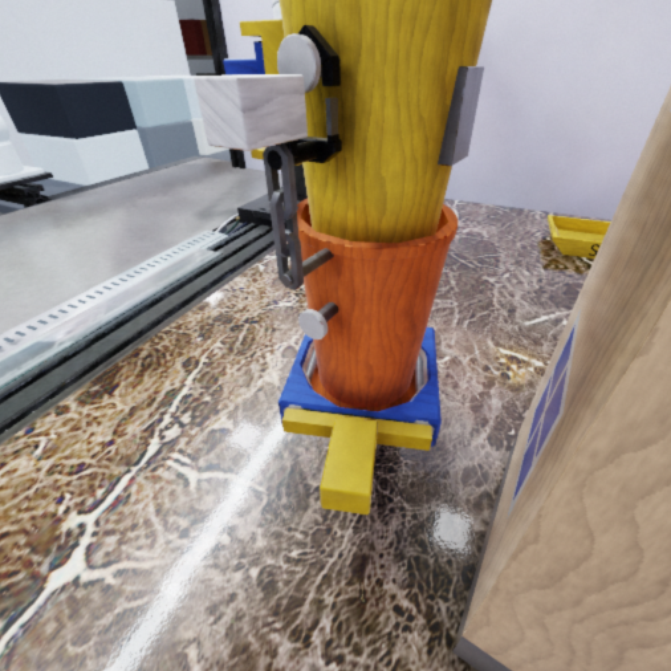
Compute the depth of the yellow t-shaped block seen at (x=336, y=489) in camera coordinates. 12.6 cm.
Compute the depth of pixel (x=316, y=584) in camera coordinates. 18.6 cm.
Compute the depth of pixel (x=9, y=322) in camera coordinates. 37.1 cm.
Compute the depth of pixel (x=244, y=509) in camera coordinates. 21.6 cm.
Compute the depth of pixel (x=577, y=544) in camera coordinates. 8.4 cm.
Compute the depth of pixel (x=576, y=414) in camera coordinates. 8.1 cm.
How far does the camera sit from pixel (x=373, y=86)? 8.5 cm.
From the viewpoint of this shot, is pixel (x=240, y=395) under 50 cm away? Yes.
